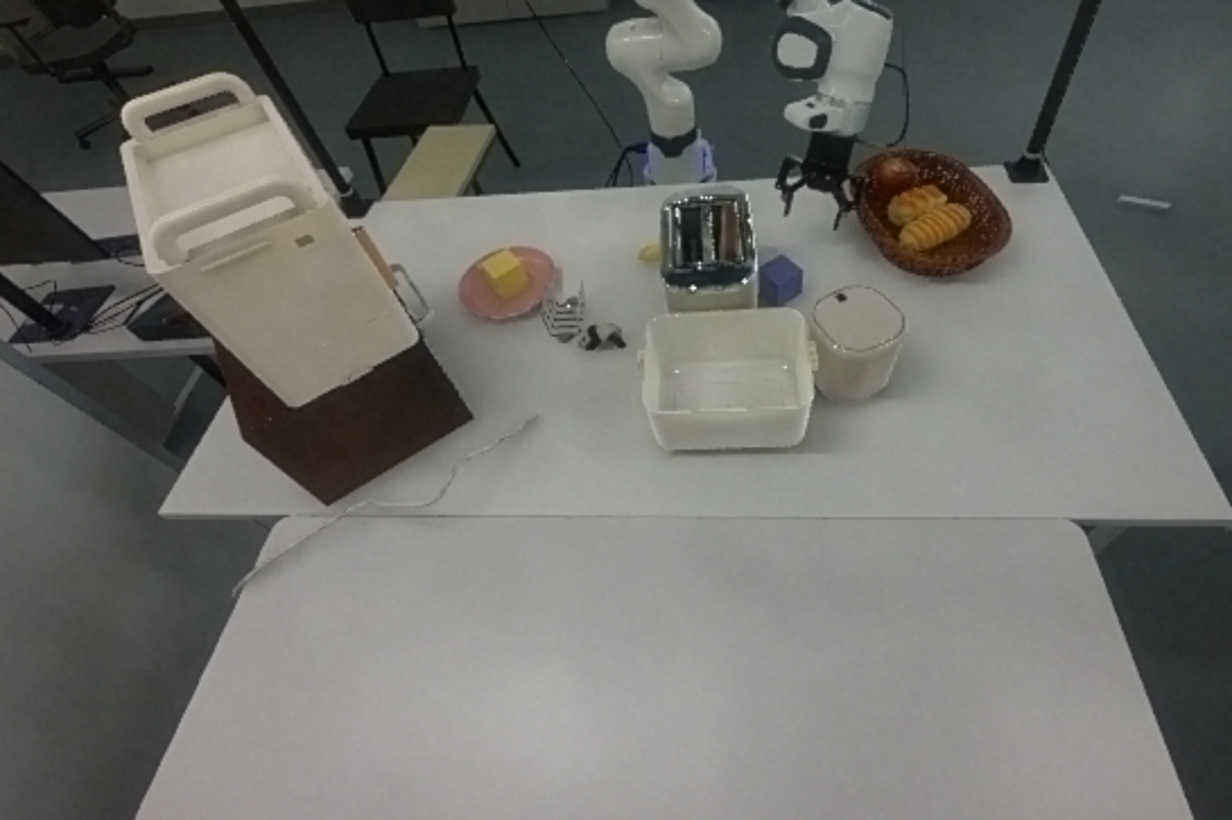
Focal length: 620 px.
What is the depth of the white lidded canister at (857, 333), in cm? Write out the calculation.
Physical span ~ 18.4 cm
Opposite edges: (857, 285), (857, 402)
Span in the image = 402 - 285 = 117 px
Distance = focal length * physical span / span in the image = 620 * 18.4 / 117 = 97.5 cm
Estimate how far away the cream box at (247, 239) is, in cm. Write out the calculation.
Physical span ~ 45.1 cm
Opposite edges: (144, 97), (351, 381)
Span in the image = sqrt((351 - 144)**2 + (381 - 97)**2) = 351 px
Distance = focal length * physical span / span in the image = 620 * 45.1 / 351 = 79.7 cm
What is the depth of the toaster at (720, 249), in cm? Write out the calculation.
Physical span ~ 15.6 cm
Opposite edges: (660, 249), (757, 249)
Span in the image = 757 - 660 = 97 px
Distance = focal length * physical span / span in the image = 620 * 15.6 / 97 = 99.7 cm
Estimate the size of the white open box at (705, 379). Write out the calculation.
Physical span ~ 25.1 cm
Opposite edges: (642, 381), (811, 376)
Span in the image = sqrt((811 - 642)**2 + (381 - 376)**2) = 169 px
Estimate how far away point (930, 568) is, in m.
0.82
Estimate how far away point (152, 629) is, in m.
1.22
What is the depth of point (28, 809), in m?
0.90
